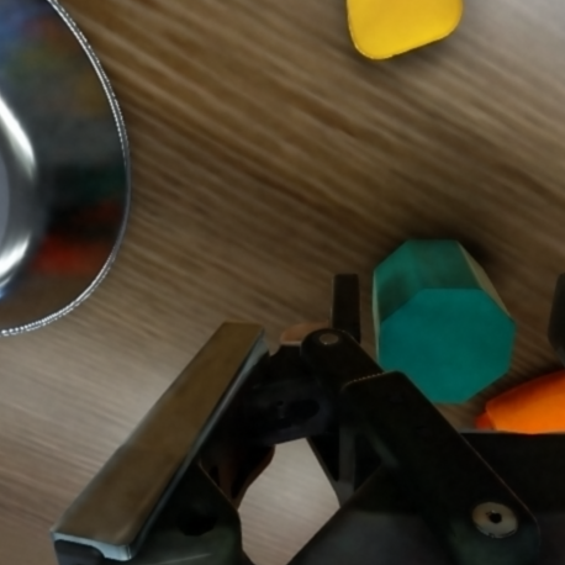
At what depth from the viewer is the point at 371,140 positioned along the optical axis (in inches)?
6.85

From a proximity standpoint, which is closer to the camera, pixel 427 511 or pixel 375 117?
pixel 427 511

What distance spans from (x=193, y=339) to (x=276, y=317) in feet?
0.108

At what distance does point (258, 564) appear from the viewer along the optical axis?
9.98 inches

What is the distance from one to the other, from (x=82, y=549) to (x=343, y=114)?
0.456ft

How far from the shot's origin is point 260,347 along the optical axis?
0.379 ft

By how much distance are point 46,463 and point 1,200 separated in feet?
0.405

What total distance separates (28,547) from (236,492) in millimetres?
200

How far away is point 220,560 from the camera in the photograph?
0.073 metres

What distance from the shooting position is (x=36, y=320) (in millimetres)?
210

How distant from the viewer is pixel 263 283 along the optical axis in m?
0.197

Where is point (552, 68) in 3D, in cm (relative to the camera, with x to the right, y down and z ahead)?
(7.9, -6.3, 16.0)

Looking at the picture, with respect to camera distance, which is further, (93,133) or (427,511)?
(93,133)

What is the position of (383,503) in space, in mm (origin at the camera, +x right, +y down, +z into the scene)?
(15, 32, 80)

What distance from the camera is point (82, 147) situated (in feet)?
0.571

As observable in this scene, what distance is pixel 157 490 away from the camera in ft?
0.253

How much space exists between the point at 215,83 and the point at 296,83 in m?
0.025

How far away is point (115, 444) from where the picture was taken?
0.765 feet

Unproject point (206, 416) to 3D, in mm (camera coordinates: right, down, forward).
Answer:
(-12, 22, 92)

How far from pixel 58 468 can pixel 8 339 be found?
61 mm

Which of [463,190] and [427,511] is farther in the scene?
[463,190]
